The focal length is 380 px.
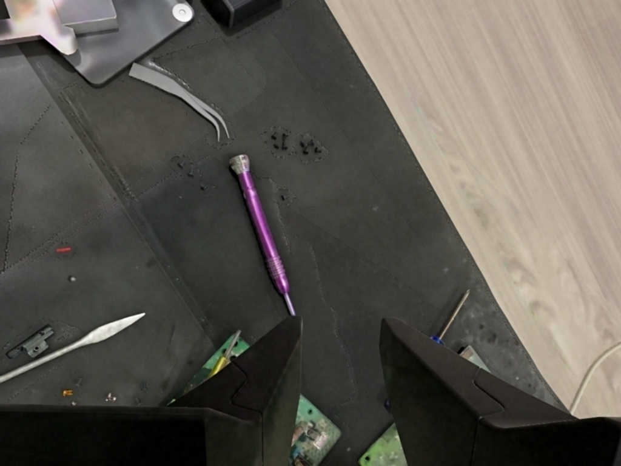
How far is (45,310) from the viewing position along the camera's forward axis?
8.83 inches

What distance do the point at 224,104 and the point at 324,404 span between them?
22.2 cm

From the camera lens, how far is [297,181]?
0.917 feet

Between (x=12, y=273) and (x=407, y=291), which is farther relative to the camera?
(x=407, y=291)

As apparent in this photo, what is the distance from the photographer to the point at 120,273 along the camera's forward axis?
9.36 inches

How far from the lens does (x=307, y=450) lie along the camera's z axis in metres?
0.253

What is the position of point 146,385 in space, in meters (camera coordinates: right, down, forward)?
(-0.101, 0.094, 0.235)

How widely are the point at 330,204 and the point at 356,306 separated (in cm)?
7.8

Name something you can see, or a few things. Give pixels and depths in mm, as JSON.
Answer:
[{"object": "yellow screwdriver", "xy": [222, 363], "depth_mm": 227}, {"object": "small grey metal bracket", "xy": [36, 338], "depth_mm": 220}, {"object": "grey curved tweezers", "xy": [139, 74], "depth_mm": 253}, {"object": "purple precision screwdriver", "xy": [250, 192], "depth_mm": 258}]

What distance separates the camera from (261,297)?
26.3 centimetres

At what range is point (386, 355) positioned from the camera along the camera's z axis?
0.099m

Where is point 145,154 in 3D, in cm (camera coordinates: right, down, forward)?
(-10.9, -5.2, 25.1)

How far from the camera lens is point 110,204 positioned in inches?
9.45

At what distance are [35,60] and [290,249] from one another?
0.200 metres

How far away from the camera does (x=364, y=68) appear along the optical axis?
0.307 m

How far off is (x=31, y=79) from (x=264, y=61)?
0.148 meters

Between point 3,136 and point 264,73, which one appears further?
point 264,73

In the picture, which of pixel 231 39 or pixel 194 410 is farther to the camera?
pixel 231 39
